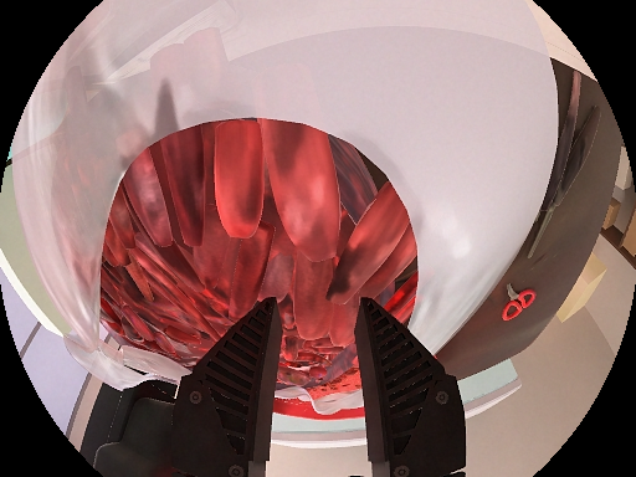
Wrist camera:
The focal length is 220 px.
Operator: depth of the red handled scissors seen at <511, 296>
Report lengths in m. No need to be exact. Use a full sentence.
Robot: Measured from the camera, the red handled scissors seen at <511, 296> are 0.31 m away.
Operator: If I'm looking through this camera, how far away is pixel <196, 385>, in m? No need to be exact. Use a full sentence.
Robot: The camera sees pixel <196, 385> at a depth of 0.05 m.
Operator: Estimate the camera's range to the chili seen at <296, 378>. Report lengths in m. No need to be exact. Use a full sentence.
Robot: The chili seen at <296, 378> is at a depth of 0.17 m.
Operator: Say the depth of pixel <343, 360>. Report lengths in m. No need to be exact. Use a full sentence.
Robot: The photo places pixel <343, 360> at a depth of 0.17 m.
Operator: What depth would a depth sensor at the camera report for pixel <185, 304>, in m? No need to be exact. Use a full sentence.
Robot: Pixel <185, 304> sits 0.10 m from the camera.
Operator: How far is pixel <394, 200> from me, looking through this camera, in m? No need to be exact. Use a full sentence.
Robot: As far as I can tell, pixel <394, 200> is 0.07 m from the camera.
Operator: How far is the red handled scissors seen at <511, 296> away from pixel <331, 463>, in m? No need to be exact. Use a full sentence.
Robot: A straight line from the red handled scissors seen at <511, 296> to pixel <331, 463> would be 1.84 m long.
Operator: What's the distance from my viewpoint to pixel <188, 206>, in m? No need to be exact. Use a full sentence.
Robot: The distance from the camera to pixel <188, 206> is 0.07 m.
